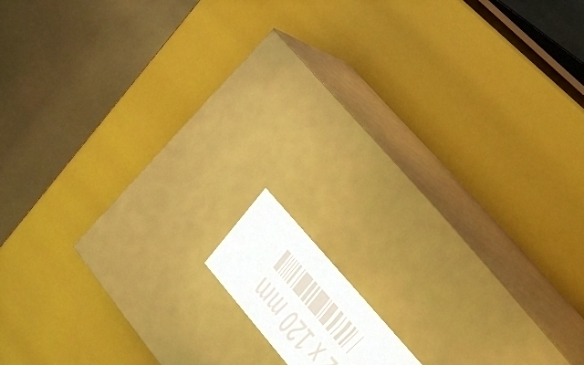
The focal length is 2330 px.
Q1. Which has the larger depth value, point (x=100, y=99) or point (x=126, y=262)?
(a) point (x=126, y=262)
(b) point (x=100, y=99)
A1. b

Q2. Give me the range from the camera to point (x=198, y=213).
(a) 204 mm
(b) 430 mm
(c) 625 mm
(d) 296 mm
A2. c

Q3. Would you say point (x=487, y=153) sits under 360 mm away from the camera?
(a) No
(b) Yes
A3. a

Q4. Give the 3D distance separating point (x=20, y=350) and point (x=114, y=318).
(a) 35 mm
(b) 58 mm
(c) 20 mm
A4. a

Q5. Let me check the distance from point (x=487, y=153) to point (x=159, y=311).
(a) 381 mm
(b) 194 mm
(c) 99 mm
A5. c

